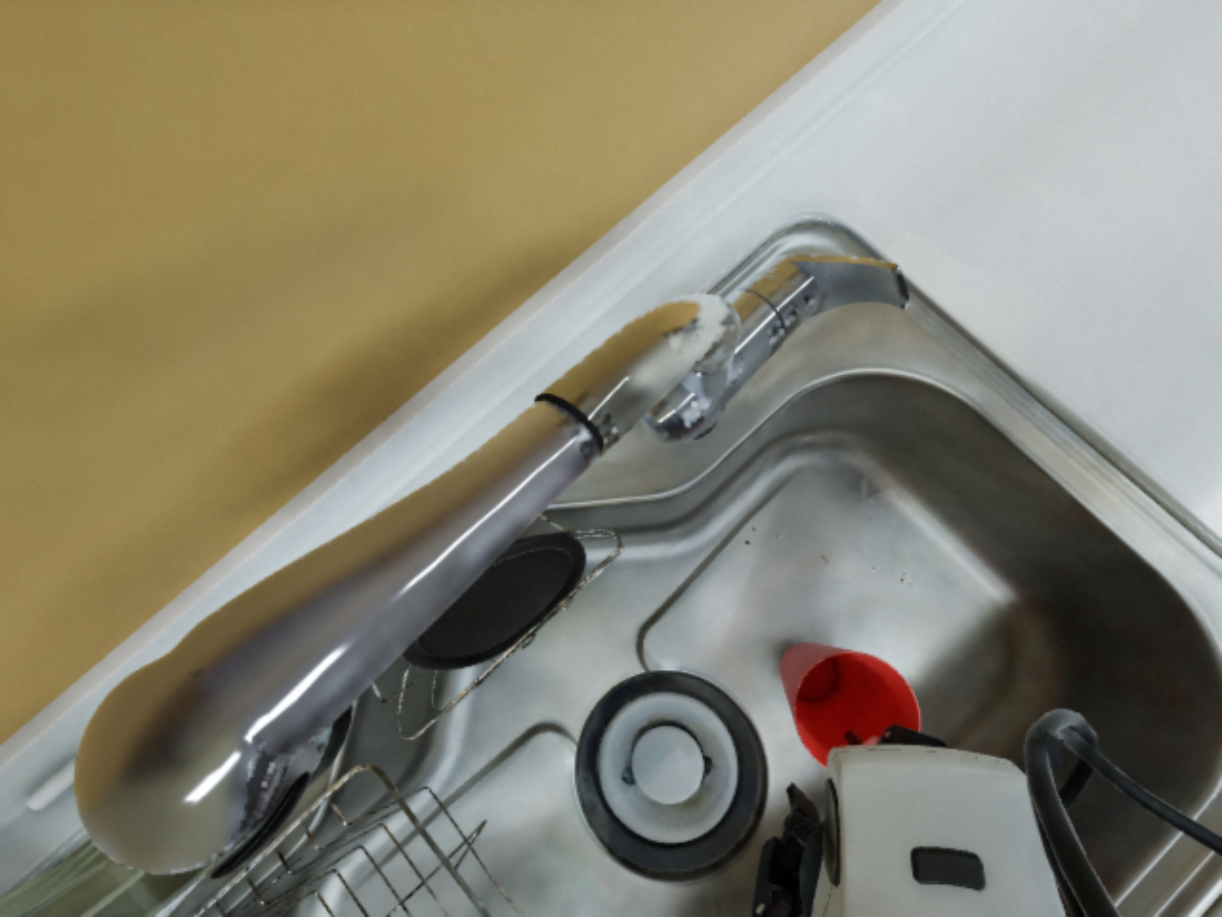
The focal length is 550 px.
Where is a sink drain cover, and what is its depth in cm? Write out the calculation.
Position in the image: (692, 768)
Edges: (598, 766), (736, 766)
Apparent span = 736 - 598 = 138 px
Actual span ≈ 14.2 cm
Depth = focal length · actual span / apparent span = 550 · 14.2 / 138 = 56.6 cm
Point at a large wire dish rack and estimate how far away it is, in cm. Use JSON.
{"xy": [438, 853], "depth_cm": 37.7}
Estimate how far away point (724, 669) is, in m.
0.565
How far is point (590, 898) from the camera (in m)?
0.530
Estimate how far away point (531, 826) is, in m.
0.546
